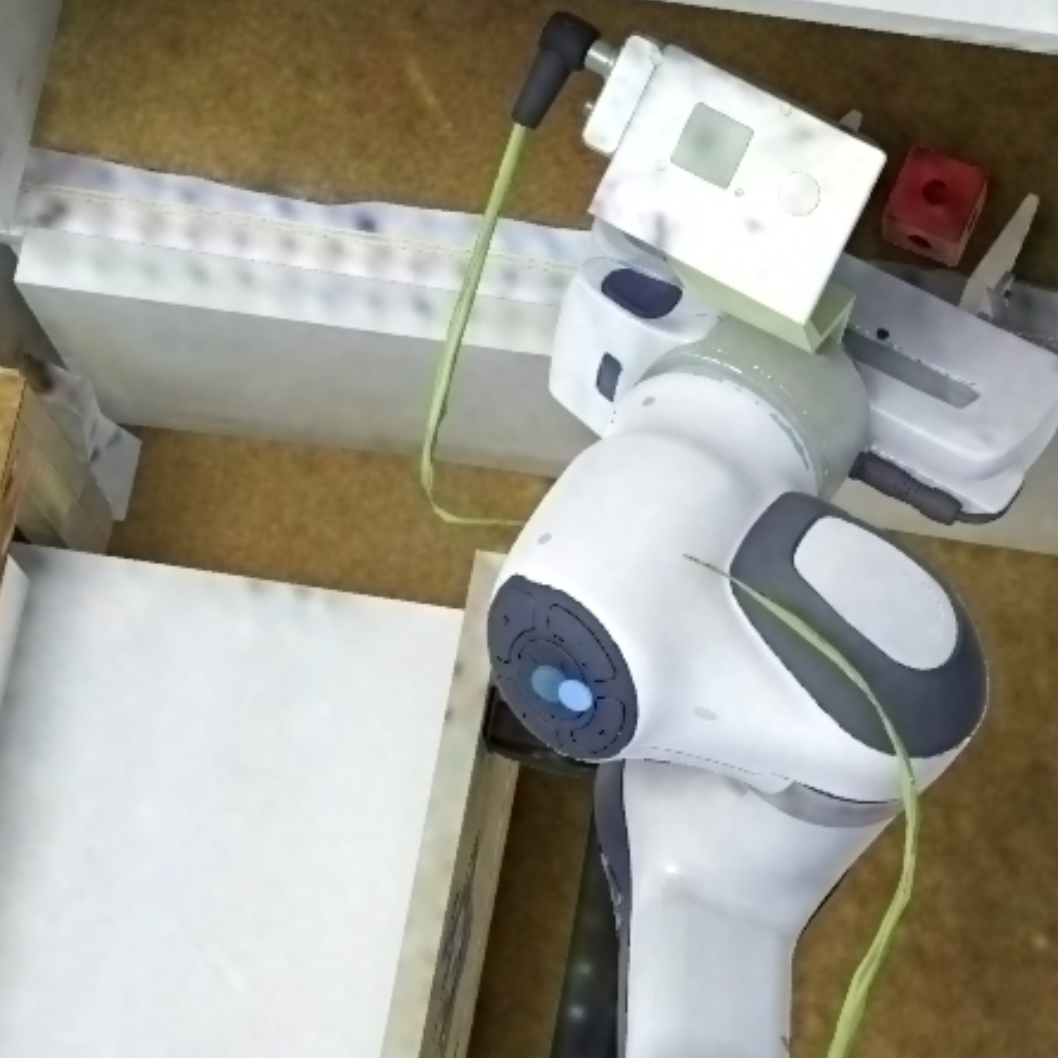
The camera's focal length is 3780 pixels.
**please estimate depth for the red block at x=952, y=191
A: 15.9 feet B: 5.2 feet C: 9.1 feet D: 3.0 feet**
B: 5.2 feet

